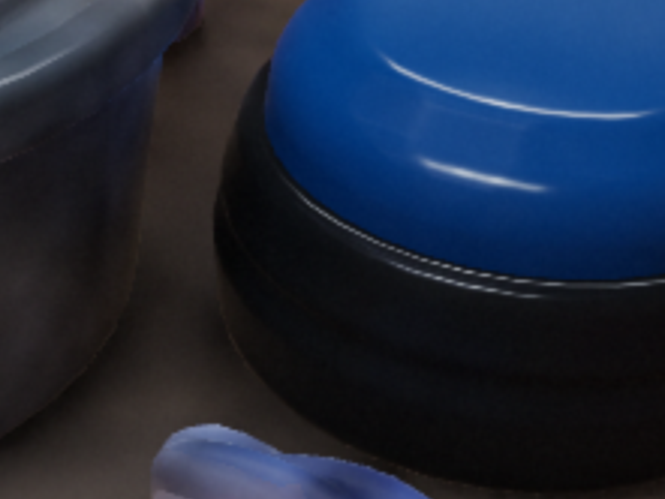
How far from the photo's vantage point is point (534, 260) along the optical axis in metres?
0.205

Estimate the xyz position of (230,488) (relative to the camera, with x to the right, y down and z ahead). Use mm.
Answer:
(-12, 27, 189)

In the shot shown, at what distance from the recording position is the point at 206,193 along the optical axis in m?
0.276

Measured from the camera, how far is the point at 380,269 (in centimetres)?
20.9

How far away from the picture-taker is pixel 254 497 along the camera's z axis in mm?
188

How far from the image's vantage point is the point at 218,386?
0.237 meters

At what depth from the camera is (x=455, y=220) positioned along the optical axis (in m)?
0.205

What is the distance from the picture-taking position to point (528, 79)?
8.28 inches

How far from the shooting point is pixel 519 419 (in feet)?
0.690

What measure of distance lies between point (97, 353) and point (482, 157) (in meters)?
0.069

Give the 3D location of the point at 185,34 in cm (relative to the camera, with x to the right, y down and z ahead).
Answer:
(-2.7, -4.0, 31.5)
